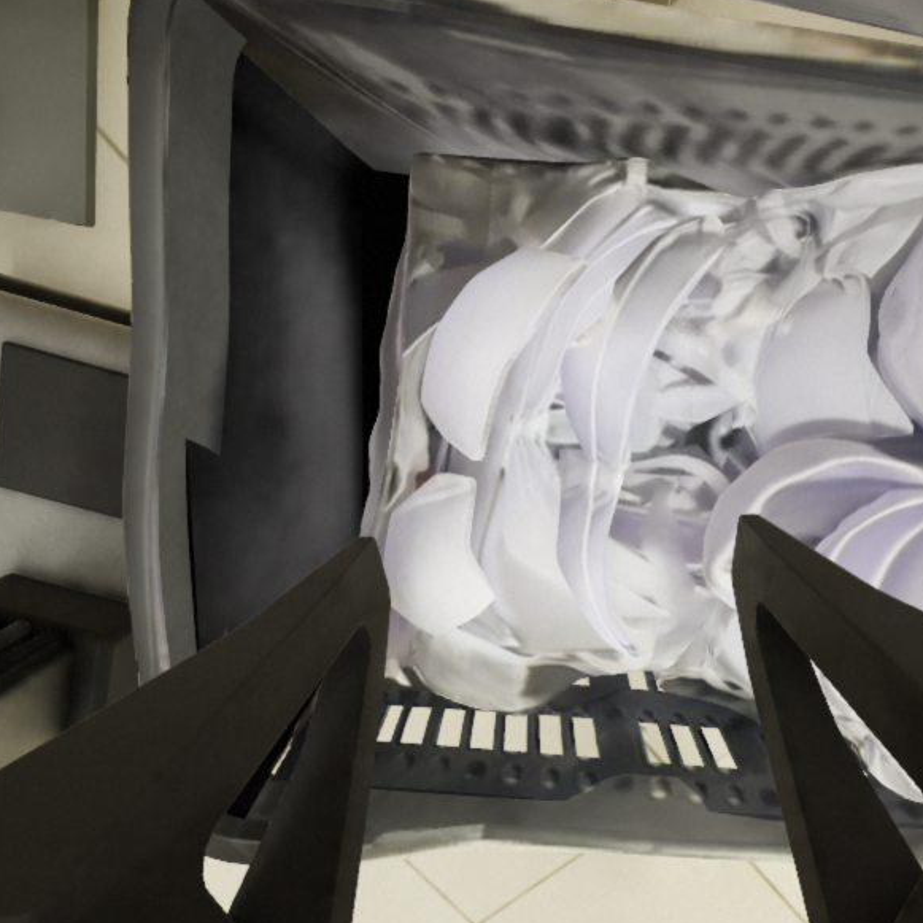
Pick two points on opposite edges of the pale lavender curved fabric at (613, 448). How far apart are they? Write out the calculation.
True size ≈ 19.4 cm
Edge pixels: (581, 609), (657, 235)
Size in the image = sqrt((657 - 581)^2 + (609 - 235)^2) = 382 px
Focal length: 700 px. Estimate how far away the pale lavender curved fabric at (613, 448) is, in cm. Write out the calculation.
Distance from the camera = focal length * true size / size in the image = 700 * 19.4 / 382 = 35.5 cm
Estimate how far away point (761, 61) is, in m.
0.240
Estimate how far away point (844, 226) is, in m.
0.357
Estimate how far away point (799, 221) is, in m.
0.385
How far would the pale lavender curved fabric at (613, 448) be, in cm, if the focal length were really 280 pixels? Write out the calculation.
Distance from the camera = focal length * true size / size in the image = 280 * 19.4 / 382 = 14.2 cm
